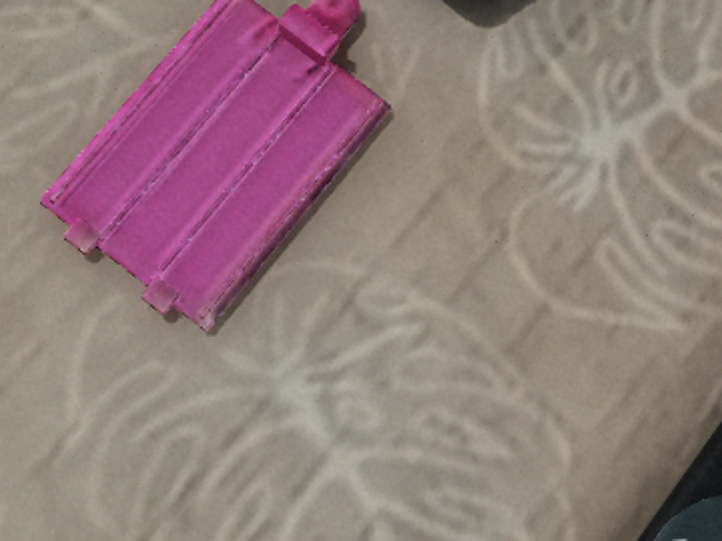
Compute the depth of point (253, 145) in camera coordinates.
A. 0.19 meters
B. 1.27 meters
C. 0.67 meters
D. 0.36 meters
D
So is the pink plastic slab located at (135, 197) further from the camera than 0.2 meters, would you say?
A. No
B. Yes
B
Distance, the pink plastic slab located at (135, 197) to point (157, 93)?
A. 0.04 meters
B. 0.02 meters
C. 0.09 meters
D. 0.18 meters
B
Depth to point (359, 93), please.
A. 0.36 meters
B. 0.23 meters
A
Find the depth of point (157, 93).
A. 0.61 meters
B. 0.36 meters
B
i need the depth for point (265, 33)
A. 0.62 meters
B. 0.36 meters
B
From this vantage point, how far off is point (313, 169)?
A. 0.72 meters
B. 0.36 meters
B
